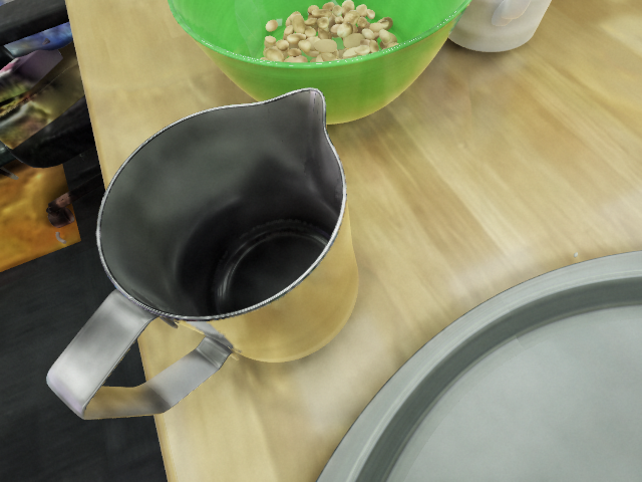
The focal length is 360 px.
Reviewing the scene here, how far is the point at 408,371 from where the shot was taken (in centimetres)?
14.2

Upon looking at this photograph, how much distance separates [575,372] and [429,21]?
19.9 cm

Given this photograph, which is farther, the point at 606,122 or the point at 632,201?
the point at 606,122

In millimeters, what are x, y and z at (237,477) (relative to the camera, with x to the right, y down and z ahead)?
(-33, 93, 141)

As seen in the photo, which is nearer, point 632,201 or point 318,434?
point 318,434

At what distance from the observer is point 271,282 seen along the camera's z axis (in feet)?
0.574

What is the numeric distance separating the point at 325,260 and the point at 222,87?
0.201 metres

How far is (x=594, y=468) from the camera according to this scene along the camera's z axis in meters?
0.131

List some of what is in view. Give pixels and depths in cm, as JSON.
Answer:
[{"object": "silver metal pitcher", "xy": [221, 199], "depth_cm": 15.1}]

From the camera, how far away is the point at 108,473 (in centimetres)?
81.1

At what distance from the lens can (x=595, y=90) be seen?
8.54 inches

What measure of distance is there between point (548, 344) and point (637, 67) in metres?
0.196

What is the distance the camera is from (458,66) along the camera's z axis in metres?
0.236

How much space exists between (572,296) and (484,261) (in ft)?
0.123

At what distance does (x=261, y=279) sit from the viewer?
6.93 inches

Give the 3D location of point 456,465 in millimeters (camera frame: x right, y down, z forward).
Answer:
(51, 84, 135)

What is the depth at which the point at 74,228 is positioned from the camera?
44.36 inches

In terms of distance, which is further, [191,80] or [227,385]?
[191,80]
